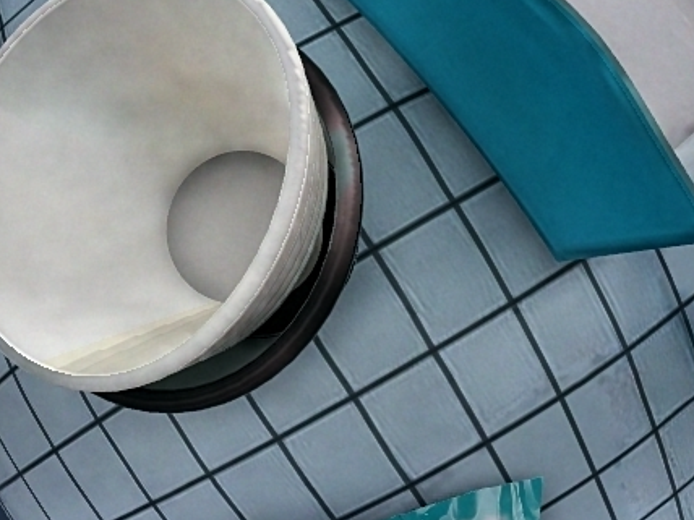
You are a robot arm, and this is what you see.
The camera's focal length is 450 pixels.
Give the depth of pixel (420, 316) relative to the camera. Answer: Approx. 17.5 centimeters.
Give me the depth of pixel (247, 162). Answer: Approx. 14.6 centimeters.
If you measured from the camera, would pixel (83, 362) or pixel (612, 389) be closer? Answer: Pixel (83, 362).
Q: distance between pixel (388, 120) and pixel (247, 162)? Answer: Approx. 6.4 centimeters.
Is pixel (668, 85) more distant from the camera than 10 centimeters? Return a boolean. Answer: True
Distance between pixel (612, 389) and pixel (668, 85) please Answer: Approx. 15.0 centimeters.
